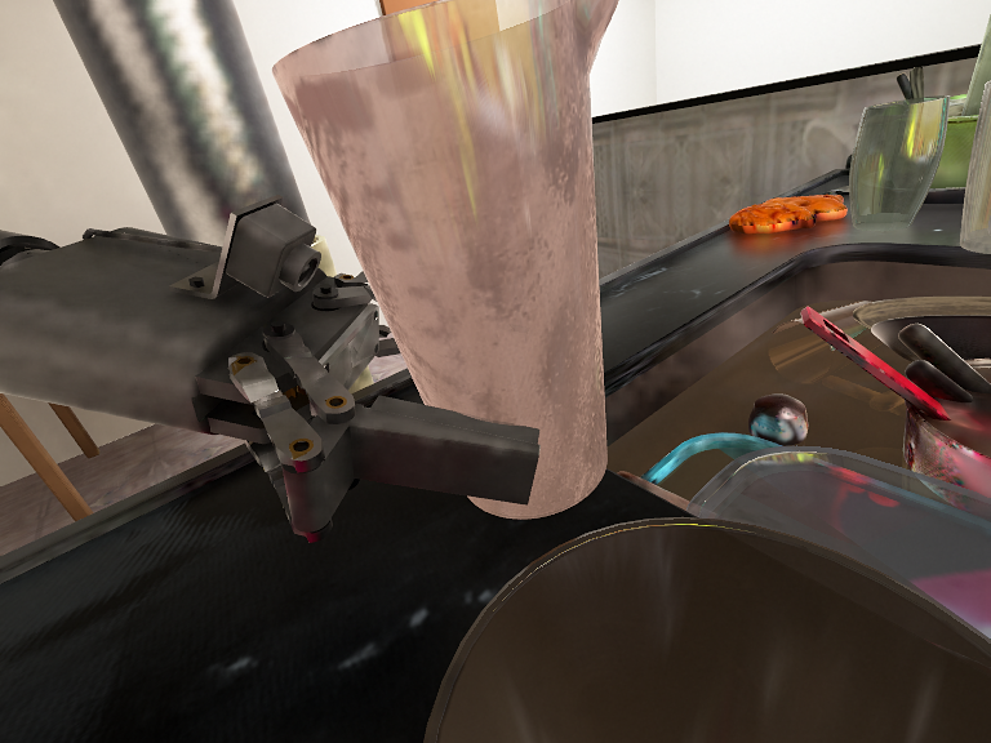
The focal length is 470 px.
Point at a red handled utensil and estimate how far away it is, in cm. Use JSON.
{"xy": [920, 404], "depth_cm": 27.5}
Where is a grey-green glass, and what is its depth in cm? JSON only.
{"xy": [881, 169], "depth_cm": 47.9}
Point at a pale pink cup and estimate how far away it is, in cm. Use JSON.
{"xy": [460, 276], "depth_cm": 12.0}
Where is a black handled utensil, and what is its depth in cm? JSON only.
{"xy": [941, 386], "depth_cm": 28.8}
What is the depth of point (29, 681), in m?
0.20
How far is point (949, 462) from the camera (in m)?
0.26
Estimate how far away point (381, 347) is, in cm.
22.0
